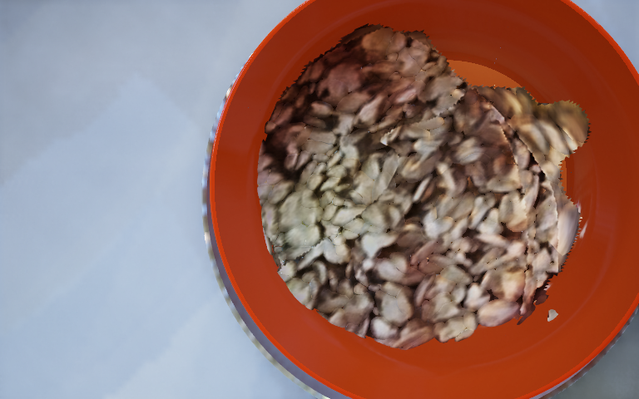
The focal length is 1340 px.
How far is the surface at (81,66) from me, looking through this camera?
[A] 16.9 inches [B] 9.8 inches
A
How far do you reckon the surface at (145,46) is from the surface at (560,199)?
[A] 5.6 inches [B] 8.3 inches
A
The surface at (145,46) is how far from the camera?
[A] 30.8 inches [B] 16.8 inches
B
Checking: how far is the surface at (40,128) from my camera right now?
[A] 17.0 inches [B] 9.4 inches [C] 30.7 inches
A
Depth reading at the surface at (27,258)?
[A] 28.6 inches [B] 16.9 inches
B
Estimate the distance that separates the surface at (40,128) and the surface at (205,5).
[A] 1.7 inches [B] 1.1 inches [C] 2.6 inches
C
